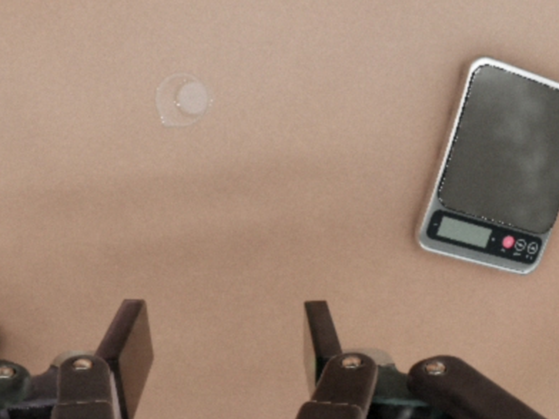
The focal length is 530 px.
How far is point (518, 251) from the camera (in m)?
0.482
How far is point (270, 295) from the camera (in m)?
0.537
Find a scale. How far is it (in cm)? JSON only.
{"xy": [479, 193], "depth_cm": 47.7}
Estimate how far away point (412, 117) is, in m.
0.504
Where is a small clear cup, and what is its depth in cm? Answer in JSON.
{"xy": [173, 109], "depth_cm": 51.2}
